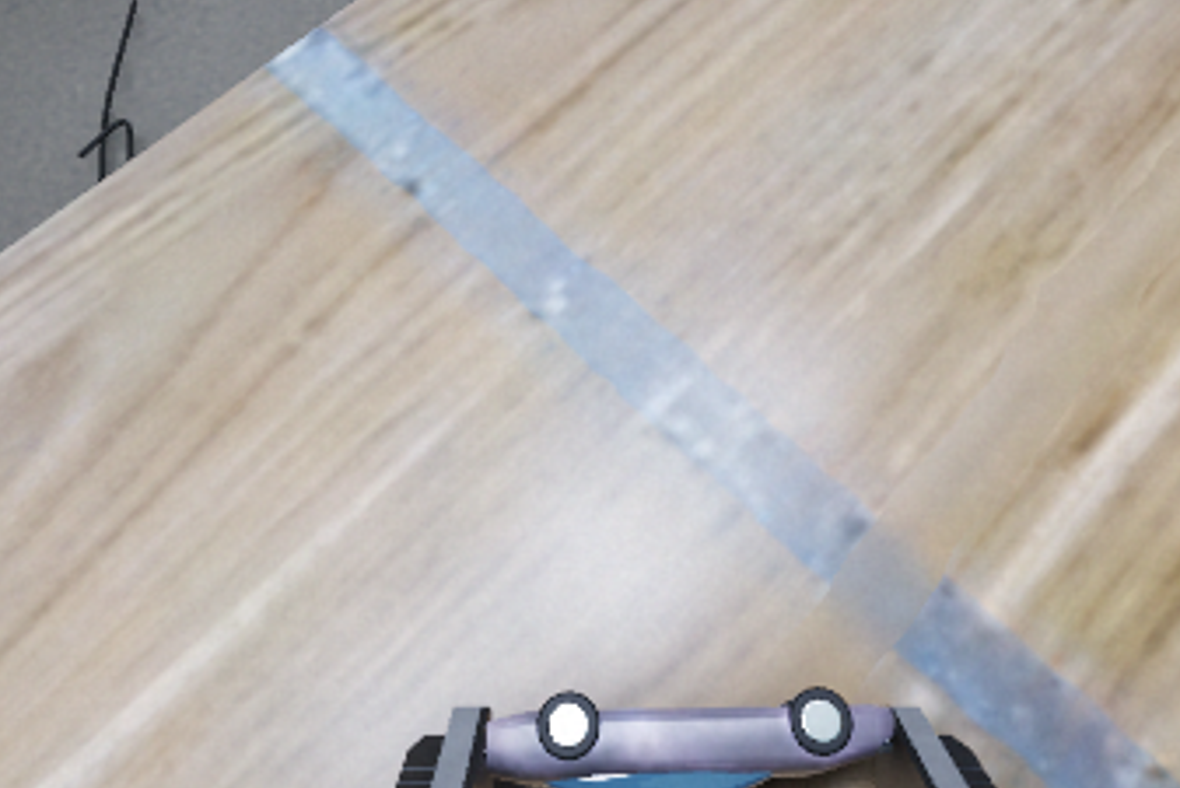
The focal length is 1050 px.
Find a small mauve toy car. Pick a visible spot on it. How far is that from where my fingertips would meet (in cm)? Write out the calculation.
Where the fingertips would meet: pixel (684, 750), depth ≈ 19.6 cm
Small mauve toy car: pixel (635, 768), depth ≈ 17.7 cm
Forward = object depth − fingertip depth = 17.7 − 19.6 = -1.9 cm
Right of the fingertips ≈ -1.0 cm
Down from the fingertips ≈ -0.5 cm
Total distance = √(forward² + right² + down²) = √((-1.9)² + (-1.0)² + (-0.5)²) = 2.2 cm
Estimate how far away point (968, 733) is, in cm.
20.4
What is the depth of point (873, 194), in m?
0.260
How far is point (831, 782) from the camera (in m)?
0.200
